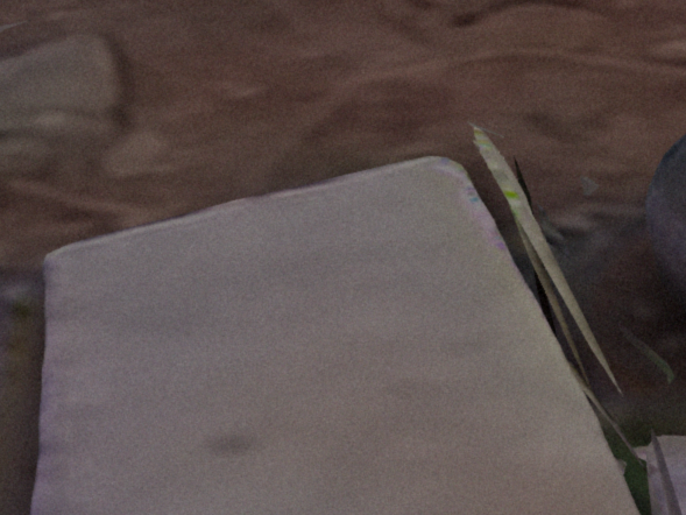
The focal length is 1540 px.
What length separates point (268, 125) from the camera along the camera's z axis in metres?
0.483

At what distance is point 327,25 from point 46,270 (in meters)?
0.173

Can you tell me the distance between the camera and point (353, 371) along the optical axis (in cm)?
33.6

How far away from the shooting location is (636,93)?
469mm

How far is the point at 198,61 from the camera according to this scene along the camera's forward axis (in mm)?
531

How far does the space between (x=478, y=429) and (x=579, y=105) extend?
7.33 inches

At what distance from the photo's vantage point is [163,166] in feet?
1.563

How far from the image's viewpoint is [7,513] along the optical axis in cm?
35.5

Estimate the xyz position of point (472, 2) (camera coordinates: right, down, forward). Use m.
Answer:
(0.045, -0.088, 0.538)

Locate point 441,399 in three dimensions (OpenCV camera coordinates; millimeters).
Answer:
(21, 29, 320)

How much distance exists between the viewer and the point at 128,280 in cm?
39.5

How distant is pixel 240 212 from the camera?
16.48 inches

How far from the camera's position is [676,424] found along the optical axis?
348 mm

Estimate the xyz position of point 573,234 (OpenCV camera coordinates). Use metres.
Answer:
(0.062, -0.006, 0.415)
